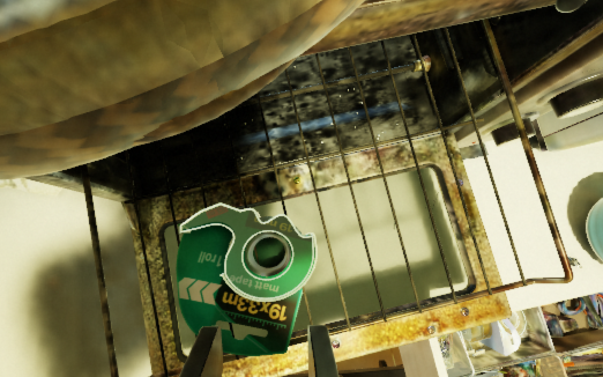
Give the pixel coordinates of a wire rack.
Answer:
(83, 172)

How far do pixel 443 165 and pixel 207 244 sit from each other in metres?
0.244

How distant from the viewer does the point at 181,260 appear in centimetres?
18.0

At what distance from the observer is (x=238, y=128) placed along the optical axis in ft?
0.931

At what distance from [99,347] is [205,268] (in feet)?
0.796

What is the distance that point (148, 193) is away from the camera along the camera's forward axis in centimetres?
25.8

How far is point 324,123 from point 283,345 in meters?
0.212

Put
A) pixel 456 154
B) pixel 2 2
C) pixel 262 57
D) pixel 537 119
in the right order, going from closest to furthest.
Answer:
1. pixel 2 2
2. pixel 262 57
3. pixel 456 154
4. pixel 537 119

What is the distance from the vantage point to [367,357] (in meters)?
1.147

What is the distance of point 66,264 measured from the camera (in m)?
0.309

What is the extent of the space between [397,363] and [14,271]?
4.363 ft

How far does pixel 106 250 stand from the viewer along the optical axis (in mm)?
315

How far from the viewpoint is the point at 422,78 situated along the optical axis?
30.1 cm

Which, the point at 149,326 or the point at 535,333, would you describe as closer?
the point at 149,326

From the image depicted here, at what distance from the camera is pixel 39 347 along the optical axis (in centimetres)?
28.8

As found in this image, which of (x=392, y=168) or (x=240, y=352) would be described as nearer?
(x=240, y=352)

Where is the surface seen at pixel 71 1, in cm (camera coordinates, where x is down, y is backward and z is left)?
(-1.9, -2.7, 2.4)

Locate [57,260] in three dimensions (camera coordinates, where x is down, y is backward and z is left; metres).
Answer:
(0.091, -0.309, 0.308)
